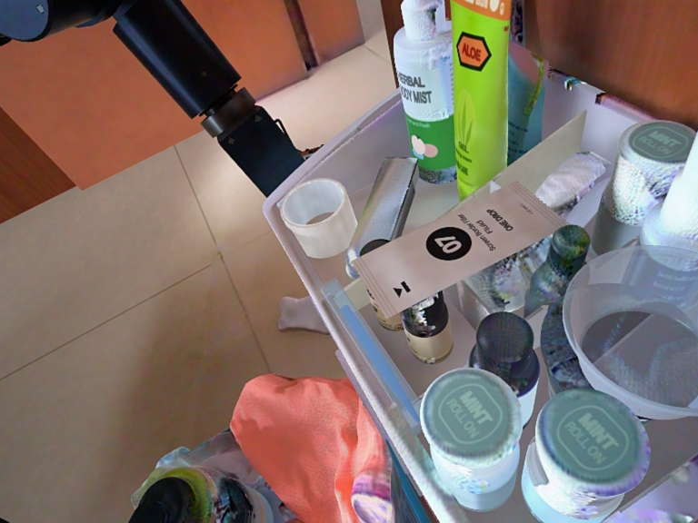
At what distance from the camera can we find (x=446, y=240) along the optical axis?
0.690ft

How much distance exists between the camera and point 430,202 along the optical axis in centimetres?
31.1

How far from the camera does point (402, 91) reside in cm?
27.6

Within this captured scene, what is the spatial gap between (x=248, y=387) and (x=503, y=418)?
22.4cm

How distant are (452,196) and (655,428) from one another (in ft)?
0.58

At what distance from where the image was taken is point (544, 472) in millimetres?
141

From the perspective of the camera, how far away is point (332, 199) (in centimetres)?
31.7

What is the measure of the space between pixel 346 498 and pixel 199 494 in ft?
0.30

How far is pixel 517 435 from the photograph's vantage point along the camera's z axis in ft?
0.45

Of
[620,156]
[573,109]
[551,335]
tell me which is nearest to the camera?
[551,335]

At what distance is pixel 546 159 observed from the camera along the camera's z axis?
0.852 feet

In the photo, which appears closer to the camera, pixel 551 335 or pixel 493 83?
pixel 551 335

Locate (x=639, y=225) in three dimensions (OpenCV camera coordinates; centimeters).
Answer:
(14.0, -1.7, 21.2)

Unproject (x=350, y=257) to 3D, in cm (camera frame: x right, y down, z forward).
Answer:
(0.1, -0.3, 27.1)

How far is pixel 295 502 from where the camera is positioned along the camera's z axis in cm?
30.1
